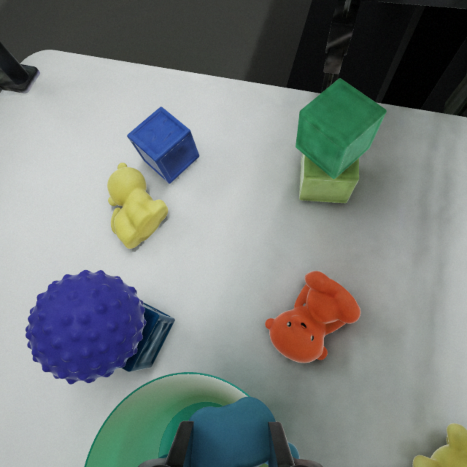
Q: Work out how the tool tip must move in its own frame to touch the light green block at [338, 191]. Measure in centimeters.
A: 11.5 centimeters to the right, 16.4 centimeters up and 16.6 centimeters forward from the fingertips.
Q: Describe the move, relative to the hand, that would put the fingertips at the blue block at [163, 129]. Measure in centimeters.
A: You'd move 7.9 centimeters to the left, 24.0 centimeters up and 18.0 centimeters forward.
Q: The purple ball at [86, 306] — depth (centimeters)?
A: 21.6 centimeters, roughly.
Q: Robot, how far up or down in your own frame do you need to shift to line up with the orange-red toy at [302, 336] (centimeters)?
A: A correction of 2.1 centimeters up.
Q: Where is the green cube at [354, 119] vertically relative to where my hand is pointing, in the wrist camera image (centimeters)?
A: You need 21.1 centimeters up.
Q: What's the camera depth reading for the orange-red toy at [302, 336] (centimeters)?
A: It's about 27.9 centimeters away.
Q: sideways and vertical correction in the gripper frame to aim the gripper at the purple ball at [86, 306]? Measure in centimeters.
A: To center the purple ball at [86, 306] on the tool axis, the gripper moves 10.1 centimeters to the left and 5.7 centimeters up.
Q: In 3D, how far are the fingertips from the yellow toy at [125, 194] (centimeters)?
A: It's 27.6 centimeters.
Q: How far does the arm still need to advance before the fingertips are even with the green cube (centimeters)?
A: 9.6 centimeters in the pointing direction.
